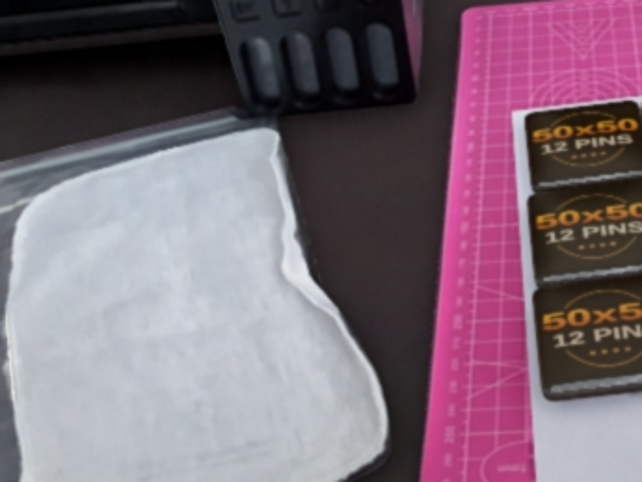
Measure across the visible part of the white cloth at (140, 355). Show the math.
True size ≈ 12.0 cm
Edges: (13, 395), (328, 298)
Size in pixels = √((328 - 13)² + (395 - 298)²) = 330 px
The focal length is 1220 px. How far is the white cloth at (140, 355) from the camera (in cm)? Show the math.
Distance = focal length · true size / size in pixels = 1220 · 12.0 / 330 = 44.4 cm
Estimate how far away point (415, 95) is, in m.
0.563
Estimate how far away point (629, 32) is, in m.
0.582
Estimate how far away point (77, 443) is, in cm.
42.6
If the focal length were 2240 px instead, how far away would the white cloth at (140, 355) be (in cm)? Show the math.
Distance = focal length · true size / size in pixels = 2240 · 12.0 / 330 = 81.5 cm
